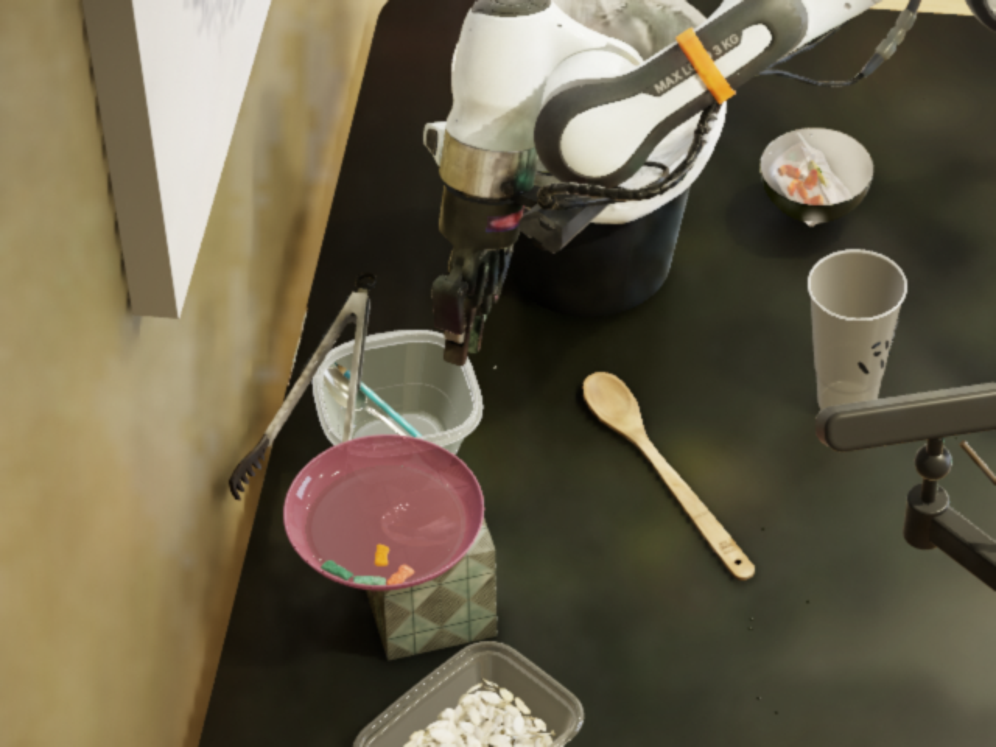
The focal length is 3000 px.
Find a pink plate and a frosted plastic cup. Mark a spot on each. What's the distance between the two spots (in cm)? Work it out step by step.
Pink plate: at (389, 511), depth ≈ 282.1 cm
Frosted plastic cup: at (867, 291), depth ≈ 301.0 cm
Gap in the image plane ≈ 51.7 cm
Depth gap = 301.0 - 282.1 = 18.9 cm
Total distance = √(gap in the image plane² + depth gap²) = √(51.7² + 18.9²) = 55.0 cm
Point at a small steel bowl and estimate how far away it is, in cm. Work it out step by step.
Position in the image: (847, 156)
Opposite edges: (761, 175), (873, 175)
Apparent span = 873 - 761 = 112 px
Actual span ≈ 12.0 cm
Distance from the camera = focal length · actual span / apparent span = 3000 · 12.0 / 112 = 321.4 cm
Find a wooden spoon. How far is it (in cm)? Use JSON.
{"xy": [609, 402], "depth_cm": 307.7}
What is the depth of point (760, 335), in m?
3.145
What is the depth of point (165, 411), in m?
2.632
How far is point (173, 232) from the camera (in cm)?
241.3
